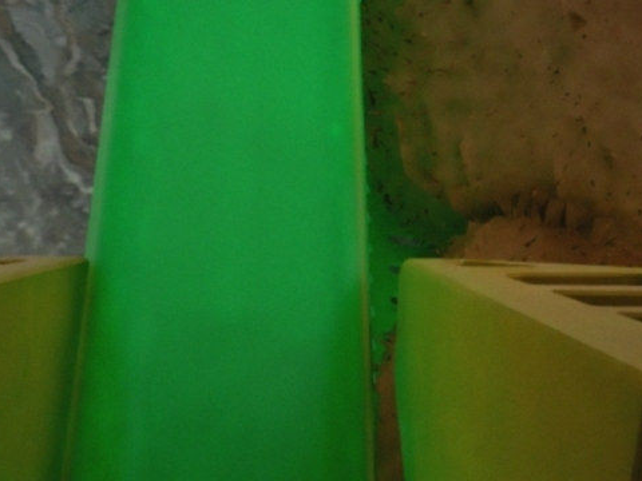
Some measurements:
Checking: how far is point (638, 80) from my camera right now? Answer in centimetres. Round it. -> 14
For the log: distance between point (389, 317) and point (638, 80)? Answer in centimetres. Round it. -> 7
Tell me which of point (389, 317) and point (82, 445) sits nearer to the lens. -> point (82, 445)
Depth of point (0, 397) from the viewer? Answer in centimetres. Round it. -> 6
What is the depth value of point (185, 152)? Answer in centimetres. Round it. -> 8
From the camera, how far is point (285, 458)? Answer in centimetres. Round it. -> 7
